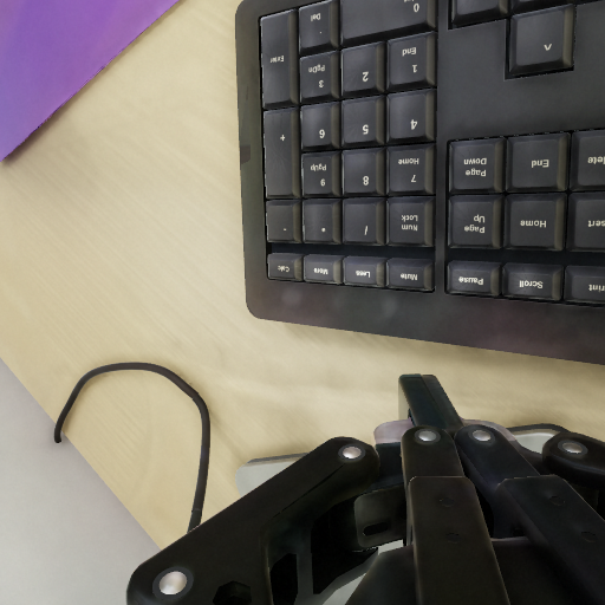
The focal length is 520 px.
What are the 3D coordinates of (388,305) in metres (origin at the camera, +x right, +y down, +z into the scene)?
(0.033, 0.001, 0.202)

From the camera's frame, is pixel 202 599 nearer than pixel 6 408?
Yes

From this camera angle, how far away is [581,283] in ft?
0.528

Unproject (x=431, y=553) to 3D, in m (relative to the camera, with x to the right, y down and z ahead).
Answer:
(0.020, 0.038, 0.081)

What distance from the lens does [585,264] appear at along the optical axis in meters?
0.166

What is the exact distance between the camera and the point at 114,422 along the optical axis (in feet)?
1.242

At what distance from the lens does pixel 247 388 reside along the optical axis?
0.970 feet

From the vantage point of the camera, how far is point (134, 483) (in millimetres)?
384

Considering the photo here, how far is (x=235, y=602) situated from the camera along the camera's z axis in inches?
3.27

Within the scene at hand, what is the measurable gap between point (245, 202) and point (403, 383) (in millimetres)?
116

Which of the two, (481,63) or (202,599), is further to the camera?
(481,63)

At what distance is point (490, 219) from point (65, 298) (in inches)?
12.11

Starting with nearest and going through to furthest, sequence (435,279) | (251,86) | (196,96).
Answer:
(435,279) → (251,86) → (196,96)

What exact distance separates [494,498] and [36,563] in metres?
0.357

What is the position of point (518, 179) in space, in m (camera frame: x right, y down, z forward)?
(0.070, -0.040, 0.165)

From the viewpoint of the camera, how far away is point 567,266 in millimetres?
167

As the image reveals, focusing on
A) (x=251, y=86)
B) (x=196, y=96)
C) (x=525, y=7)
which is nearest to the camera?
(x=525, y=7)

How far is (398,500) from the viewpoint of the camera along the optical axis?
11.7 centimetres

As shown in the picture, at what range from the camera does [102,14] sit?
0.277m

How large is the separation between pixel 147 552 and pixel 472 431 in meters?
0.344

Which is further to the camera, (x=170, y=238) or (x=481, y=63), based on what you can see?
(x=170, y=238)

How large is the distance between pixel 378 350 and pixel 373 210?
2.93 inches
